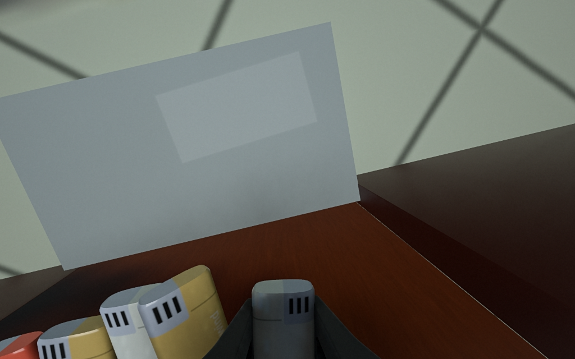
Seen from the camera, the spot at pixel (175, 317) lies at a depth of 7.6 centimetres.
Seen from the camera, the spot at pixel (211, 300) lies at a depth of 8.5 centimetres.
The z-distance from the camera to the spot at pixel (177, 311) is 7.7 centimetres.
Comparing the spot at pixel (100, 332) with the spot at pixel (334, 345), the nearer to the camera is the spot at pixel (334, 345).
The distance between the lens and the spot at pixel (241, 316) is 7.8 centimetres.
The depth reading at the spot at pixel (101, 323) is 8.7 centimetres.
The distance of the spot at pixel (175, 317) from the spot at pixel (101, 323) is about 3.7 centimetres.
